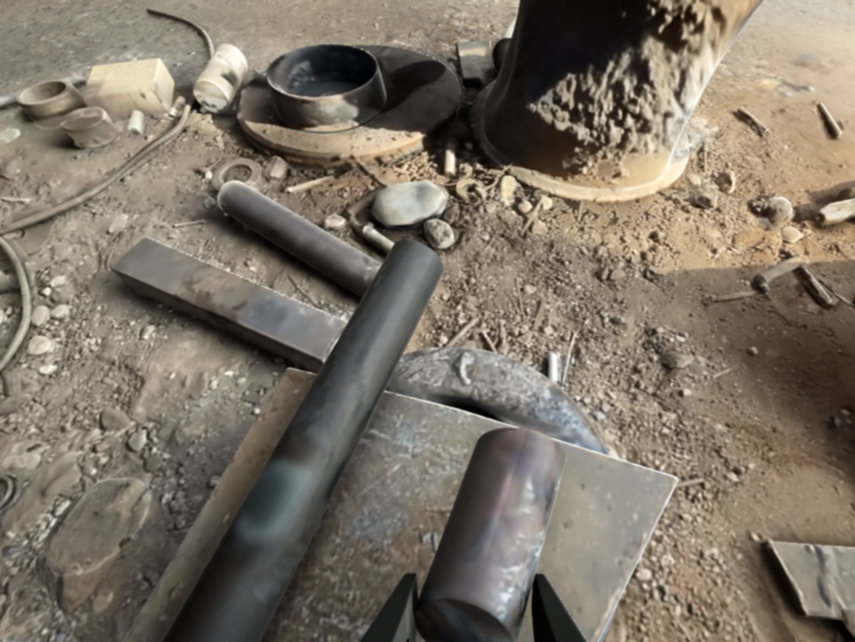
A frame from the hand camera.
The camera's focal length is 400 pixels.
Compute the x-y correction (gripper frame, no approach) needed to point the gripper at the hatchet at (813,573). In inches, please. 8.1 right, 4.2 down
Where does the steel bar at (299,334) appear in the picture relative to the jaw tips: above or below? above
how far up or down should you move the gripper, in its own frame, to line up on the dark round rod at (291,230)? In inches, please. 3.4 up
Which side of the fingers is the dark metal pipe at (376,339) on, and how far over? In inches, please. 1.6 left
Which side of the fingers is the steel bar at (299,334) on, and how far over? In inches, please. 5.3 left
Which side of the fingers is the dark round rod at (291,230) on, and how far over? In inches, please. 6.5 left
